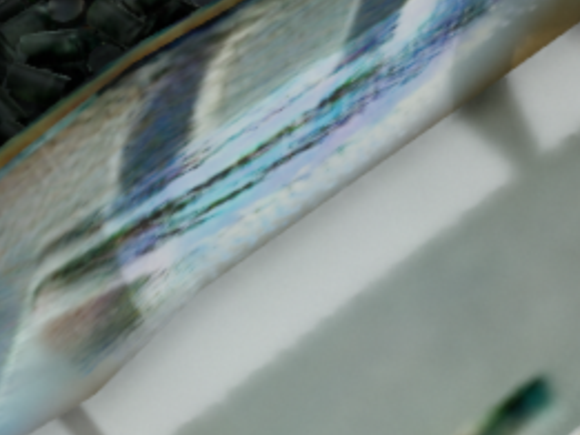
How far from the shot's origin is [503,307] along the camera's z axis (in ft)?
0.793

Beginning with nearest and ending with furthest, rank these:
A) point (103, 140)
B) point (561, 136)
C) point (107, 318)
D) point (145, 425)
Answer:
1. point (103, 140)
2. point (107, 318)
3. point (145, 425)
4. point (561, 136)

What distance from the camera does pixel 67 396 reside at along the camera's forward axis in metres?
0.222

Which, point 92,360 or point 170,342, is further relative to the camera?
point 170,342

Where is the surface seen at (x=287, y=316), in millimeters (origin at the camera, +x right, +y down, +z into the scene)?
(-1, 25, 241)

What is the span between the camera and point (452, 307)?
0.242 m

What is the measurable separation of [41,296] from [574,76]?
16.9 centimetres

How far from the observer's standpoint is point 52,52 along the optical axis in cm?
24.4

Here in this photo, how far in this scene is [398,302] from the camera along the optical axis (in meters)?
0.242

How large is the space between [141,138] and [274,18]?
3.1 centimetres

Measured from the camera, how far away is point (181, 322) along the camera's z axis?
240mm

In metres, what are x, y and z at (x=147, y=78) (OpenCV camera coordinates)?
(-0.023, -0.022, 0.151)

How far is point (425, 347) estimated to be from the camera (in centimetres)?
23.8

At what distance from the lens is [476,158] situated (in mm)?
259

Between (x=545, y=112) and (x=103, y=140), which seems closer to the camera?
(x=103, y=140)

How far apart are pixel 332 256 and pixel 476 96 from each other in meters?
0.064

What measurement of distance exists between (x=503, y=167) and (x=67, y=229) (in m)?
0.136

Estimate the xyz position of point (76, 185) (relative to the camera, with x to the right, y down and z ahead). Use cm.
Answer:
(-3.5, -0.5, 15.4)

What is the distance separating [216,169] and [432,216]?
3.15 inches

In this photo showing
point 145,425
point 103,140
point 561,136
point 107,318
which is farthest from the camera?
point 561,136

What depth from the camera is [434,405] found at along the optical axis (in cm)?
23.2

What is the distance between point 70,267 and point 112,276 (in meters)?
0.020
